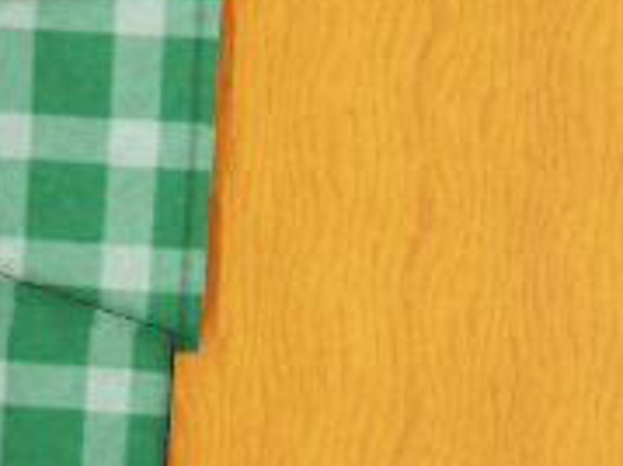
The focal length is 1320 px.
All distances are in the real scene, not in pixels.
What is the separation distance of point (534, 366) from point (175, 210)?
0.414ft

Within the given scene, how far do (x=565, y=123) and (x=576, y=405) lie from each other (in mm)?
92

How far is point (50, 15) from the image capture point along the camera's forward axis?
410mm

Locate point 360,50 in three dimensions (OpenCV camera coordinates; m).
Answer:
(0.016, -0.058, 0.420)

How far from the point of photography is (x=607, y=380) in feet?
1.42

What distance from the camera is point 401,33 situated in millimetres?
419

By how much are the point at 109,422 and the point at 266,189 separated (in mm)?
90

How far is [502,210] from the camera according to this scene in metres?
0.42

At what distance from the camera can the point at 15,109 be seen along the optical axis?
413 millimetres

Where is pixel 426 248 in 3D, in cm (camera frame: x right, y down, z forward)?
(3.7, 0.5, 42.7)

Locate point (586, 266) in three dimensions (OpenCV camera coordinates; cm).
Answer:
(8.9, 1.1, 42.7)

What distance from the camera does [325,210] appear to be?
1.397 feet

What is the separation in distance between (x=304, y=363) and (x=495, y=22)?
126 mm

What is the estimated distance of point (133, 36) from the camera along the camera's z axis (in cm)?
41.1

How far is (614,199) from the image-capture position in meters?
0.42

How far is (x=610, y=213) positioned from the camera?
0.42 m
